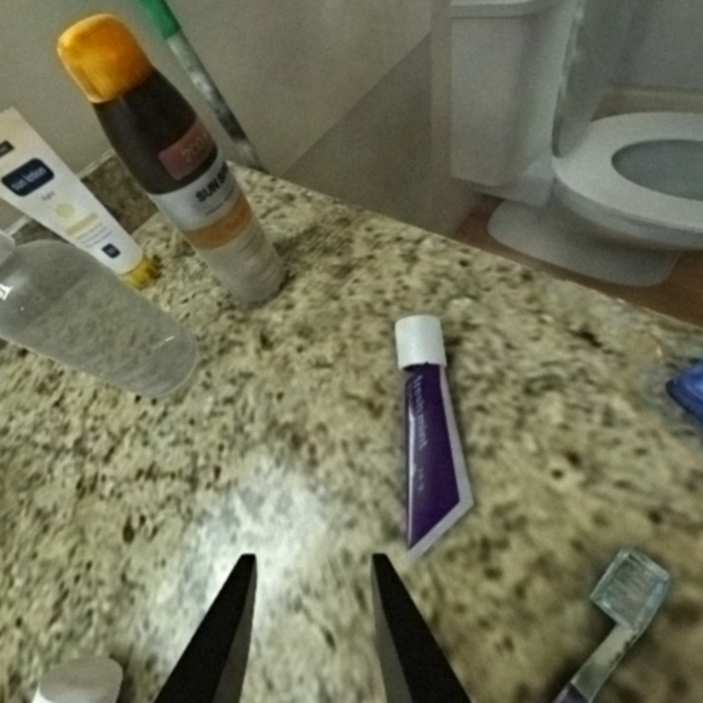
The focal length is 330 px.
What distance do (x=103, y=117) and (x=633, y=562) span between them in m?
0.307

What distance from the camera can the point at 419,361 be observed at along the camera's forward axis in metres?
0.199

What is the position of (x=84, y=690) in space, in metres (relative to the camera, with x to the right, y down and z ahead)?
(-0.126, 0.149, 0.167)

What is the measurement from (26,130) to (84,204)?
5.9cm

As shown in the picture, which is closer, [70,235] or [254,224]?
[254,224]

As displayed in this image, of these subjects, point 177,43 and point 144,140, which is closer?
point 144,140

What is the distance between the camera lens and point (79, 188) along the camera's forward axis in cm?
22.1

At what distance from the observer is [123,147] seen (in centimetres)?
13.9

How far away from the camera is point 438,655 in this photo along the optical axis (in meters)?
0.083

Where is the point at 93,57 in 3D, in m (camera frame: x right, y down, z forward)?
(-0.111, -0.127, 0.108)

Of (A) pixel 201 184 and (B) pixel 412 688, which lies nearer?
(B) pixel 412 688

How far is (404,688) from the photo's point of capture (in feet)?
0.263

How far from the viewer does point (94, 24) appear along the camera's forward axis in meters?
0.104

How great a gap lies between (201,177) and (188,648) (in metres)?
0.191

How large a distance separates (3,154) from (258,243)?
0.186 metres

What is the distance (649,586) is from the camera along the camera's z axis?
166 millimetres

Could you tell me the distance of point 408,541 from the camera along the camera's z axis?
192 mm

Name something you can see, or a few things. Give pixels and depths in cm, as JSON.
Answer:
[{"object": "sunscreen bottle", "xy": [210, 197], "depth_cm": 17.5}, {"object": "clear bottle", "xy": [56, 320], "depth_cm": 15.1}]
